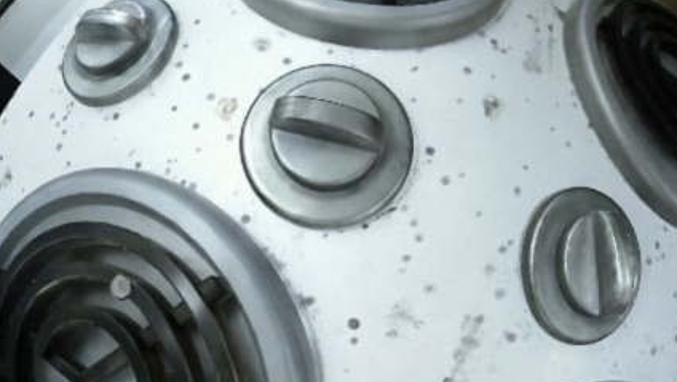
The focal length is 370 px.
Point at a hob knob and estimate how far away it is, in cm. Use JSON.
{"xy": [321, 152], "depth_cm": 10.0}
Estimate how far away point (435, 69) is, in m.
0.123
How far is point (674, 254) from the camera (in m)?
0.103
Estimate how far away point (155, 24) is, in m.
0.120
